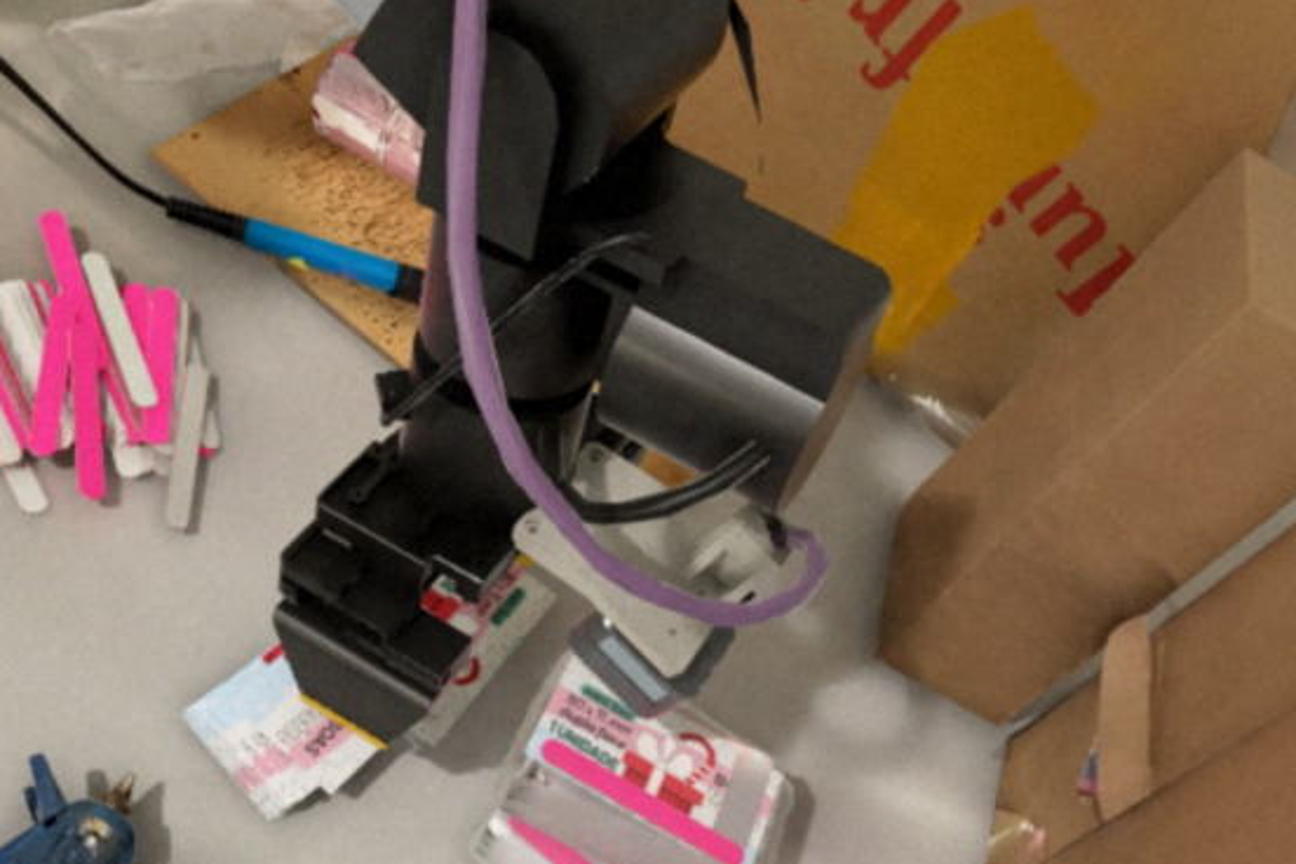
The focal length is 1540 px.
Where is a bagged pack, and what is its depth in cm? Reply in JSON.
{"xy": [642, 785], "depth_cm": 53.1}
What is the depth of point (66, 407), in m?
0.588
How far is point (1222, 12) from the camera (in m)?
0.576
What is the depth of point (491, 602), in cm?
59.1
